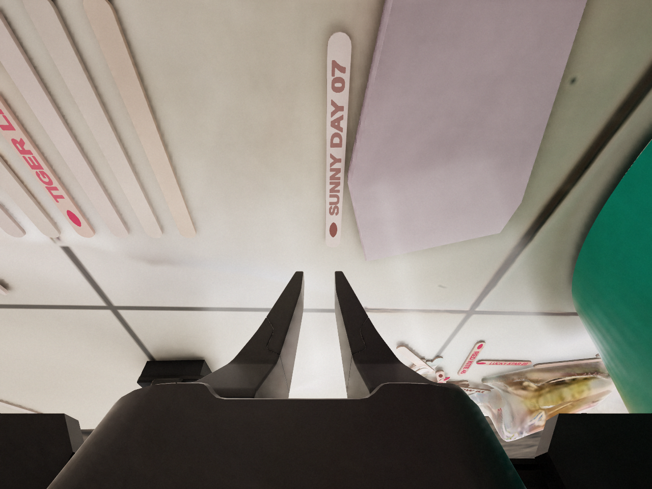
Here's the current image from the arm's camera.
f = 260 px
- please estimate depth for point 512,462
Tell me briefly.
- The distance between the lens and point 512,462 is 80 mm.
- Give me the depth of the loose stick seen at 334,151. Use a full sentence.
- The camera depth at the loose stick seen at 334,151 is 134 mm.
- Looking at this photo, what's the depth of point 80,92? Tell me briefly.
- The depth of point 80,92 is 113 mm.
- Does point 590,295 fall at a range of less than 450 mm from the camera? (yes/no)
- Yes
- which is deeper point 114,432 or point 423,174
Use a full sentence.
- Given point 114,432 and point 423,174, the farther one from the lens is point 423,174.
